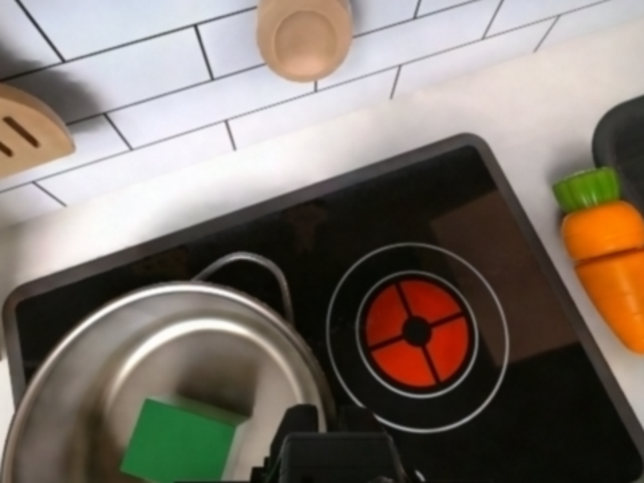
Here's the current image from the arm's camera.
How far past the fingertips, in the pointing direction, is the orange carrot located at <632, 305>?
4.0 cm.

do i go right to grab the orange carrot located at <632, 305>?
Yes.

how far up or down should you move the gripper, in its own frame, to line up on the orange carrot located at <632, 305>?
3.6 cm up.

